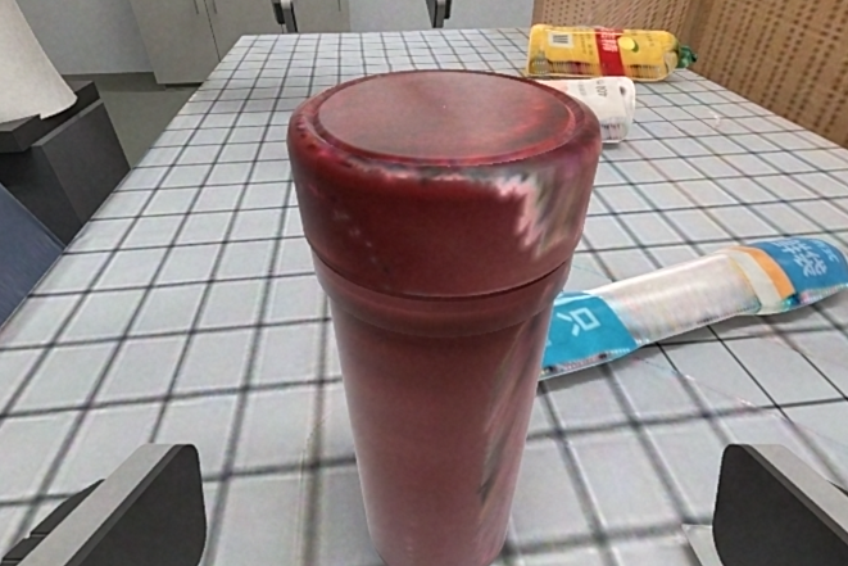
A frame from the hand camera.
1. gripper pushed 10 inches where it points... still short of the spot at 653,288?
A. Yes
B. No
B. No
2. Does the extended centerline of the gripper come within 0.85 inches of the spot at 354,293?
A. Yes
B. No
B. No
3. do i go right to grab the spot at 653,288?
A. No
B. Yes
B. Yes
